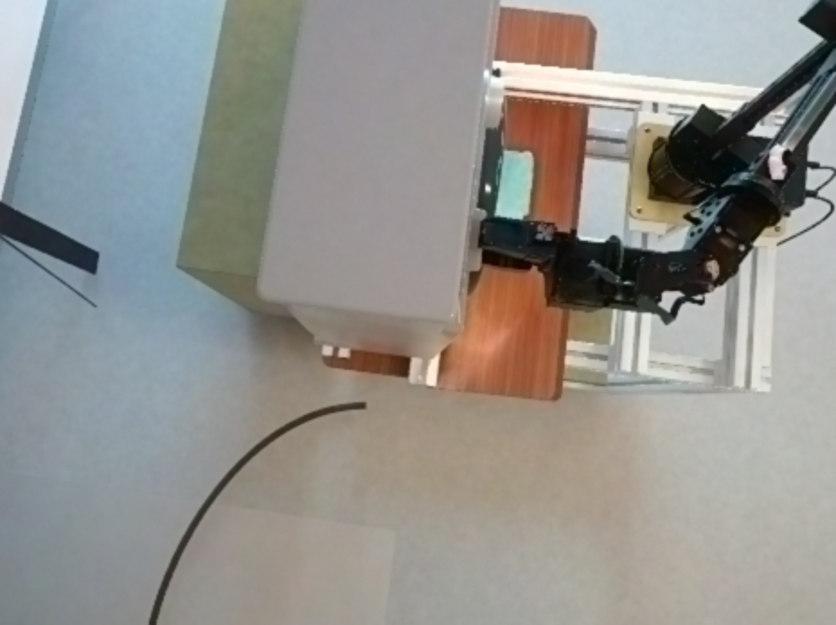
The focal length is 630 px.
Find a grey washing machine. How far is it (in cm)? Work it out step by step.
Location: (394, 114)
Opposite edges: (291, 80), (481, 102)
Apparent size = sqrt((481 - 291)**2 + (102 - 80)**2) = 191 px
Physical size ~ 14.1 cm
Distance from the camera = focal length * physical size / apparent size = 630 * 14.1 / 191 = 46.5 cm
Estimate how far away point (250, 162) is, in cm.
112.3
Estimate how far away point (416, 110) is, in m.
0.46
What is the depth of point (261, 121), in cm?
113.4
